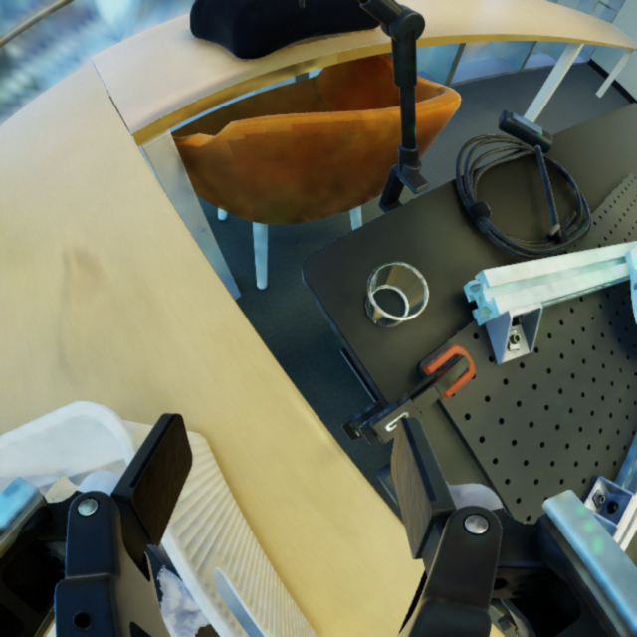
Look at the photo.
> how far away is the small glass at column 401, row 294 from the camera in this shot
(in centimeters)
28.2 centimeters.
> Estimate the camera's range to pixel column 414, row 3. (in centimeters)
59.1 centimeters.
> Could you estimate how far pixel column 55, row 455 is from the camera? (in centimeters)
15.0 centimeters.
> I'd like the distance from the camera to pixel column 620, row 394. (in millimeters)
260 millimeters.
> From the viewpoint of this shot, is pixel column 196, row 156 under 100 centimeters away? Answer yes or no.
Yes.
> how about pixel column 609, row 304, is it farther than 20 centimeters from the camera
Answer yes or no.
Yes.
